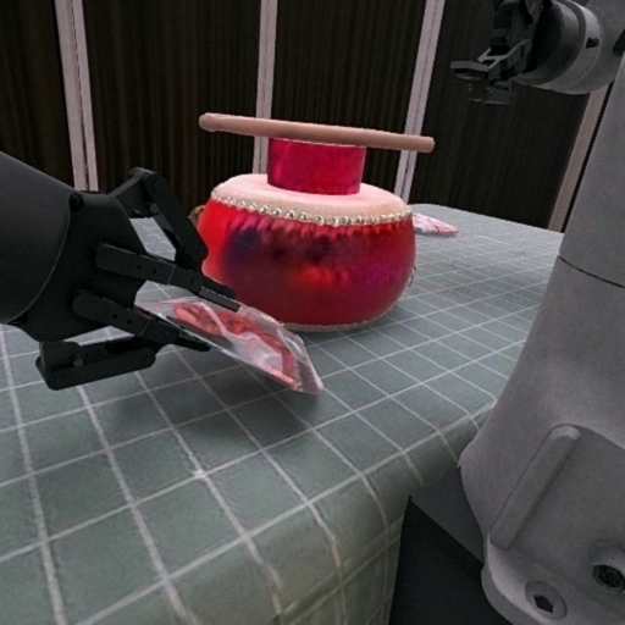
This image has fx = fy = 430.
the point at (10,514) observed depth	212 mm
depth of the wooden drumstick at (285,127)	418 mm
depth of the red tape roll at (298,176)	417 mm
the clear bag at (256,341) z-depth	282 mm
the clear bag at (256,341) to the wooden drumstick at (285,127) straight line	241 mm
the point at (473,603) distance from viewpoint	230 mm
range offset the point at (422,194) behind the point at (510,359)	1206 mm
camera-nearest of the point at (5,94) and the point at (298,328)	the point at (298,328)
